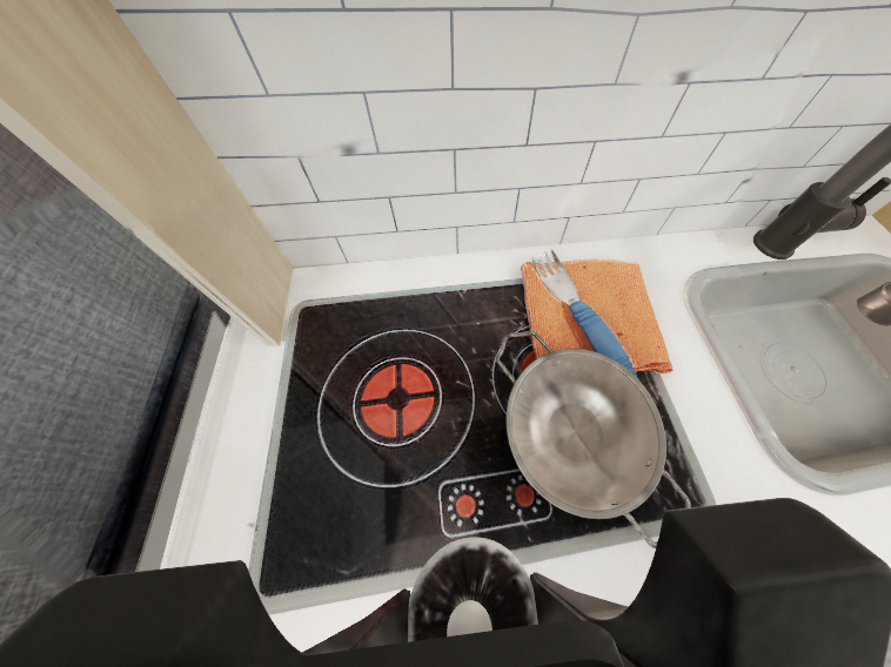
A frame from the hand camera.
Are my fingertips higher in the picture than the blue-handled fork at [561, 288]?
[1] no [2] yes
1
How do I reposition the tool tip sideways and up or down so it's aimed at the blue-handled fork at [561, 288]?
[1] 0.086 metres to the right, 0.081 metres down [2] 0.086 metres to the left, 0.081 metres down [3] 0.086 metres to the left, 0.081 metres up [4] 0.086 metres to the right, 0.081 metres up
4
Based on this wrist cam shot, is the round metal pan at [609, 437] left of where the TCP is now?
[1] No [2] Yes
1
